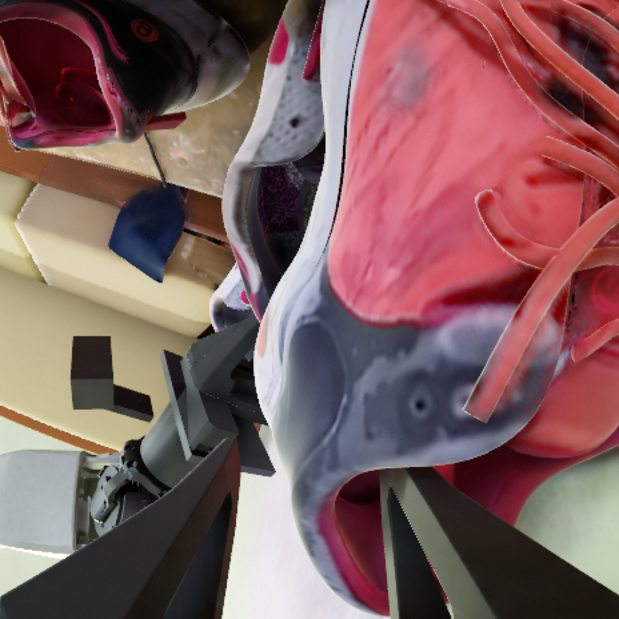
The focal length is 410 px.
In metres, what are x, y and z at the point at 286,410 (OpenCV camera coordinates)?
(-0.006, 0.027, 0.109)

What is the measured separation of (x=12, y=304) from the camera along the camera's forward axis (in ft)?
3.489

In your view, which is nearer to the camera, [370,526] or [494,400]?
[494,400]

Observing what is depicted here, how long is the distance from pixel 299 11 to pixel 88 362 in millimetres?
199

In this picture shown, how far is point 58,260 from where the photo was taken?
0.926m

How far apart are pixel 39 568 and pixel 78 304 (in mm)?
1251

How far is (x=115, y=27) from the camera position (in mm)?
146

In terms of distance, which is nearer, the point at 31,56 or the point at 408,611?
the point at 408,611

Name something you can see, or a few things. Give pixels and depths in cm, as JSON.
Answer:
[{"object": "blue cloth", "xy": [163, 222], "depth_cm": 83.3}, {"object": "red shoe", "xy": [114, 60], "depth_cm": 14.3}]

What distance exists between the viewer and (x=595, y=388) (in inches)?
2.95

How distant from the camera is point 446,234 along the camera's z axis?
0.221ft

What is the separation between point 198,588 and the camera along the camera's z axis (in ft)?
0.255

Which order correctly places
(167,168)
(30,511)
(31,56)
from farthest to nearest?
1. (167,168)
2. (30,511)
3. (31,56)

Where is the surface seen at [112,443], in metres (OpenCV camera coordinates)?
(-0.584, 0.394, 1.071)

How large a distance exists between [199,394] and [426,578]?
0.175m

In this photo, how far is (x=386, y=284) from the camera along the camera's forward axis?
0.079 m

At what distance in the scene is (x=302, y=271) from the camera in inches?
4.62

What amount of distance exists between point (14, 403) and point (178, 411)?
3.670 ft
